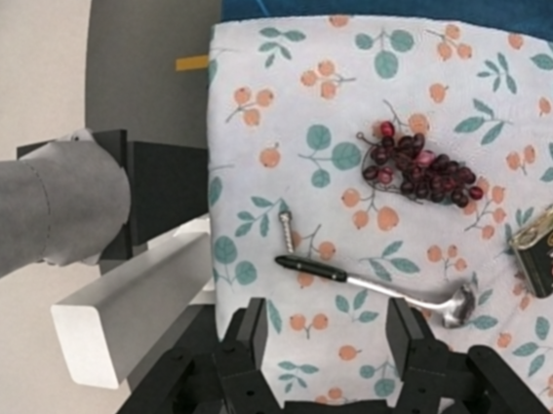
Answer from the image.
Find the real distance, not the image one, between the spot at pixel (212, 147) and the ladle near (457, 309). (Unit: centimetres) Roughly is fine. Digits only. 35
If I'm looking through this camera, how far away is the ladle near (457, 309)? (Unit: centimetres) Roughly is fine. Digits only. 36
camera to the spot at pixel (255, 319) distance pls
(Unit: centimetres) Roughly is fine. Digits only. 14
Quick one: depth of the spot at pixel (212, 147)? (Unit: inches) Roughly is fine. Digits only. 17
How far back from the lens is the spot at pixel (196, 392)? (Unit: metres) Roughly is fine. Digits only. 0.11
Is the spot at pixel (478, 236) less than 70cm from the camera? Yes.
